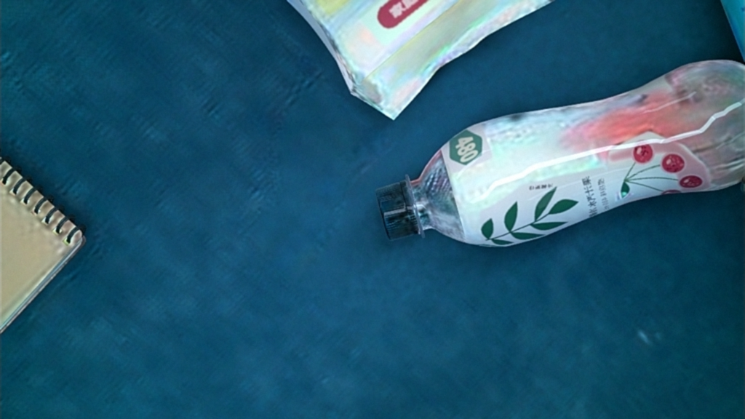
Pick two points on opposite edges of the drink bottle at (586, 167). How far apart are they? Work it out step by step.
Physical span ≈ 6.0 cm
Edge pixels: (570, 105), (599, 213)
Span in pixels = √((599 - 570)² + (213 - 105)²) = 112 px
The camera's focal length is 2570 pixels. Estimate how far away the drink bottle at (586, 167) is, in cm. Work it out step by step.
Distance = focal length × physical span / span in pixels = 2570 × 6.0 / 112 = 137.7 cm
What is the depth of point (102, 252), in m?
1.43
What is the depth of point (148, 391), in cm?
140.7
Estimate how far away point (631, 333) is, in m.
1.39
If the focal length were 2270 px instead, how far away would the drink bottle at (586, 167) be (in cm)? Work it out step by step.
Distance = focal length × physical span / span in pixels = 2270 × 6.0 / 112 = 121.6 cm
